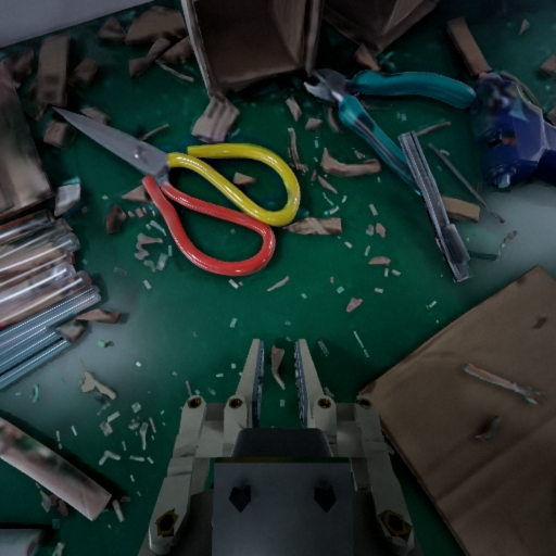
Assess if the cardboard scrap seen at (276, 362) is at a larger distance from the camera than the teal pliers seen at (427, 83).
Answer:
Nope.
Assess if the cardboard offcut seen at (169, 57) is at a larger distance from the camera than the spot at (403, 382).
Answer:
Yep.
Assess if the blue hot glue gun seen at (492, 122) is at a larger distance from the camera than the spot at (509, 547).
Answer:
Yep.
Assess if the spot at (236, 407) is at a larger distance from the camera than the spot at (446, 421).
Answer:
Nope.
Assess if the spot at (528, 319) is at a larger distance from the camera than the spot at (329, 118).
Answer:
Nope.
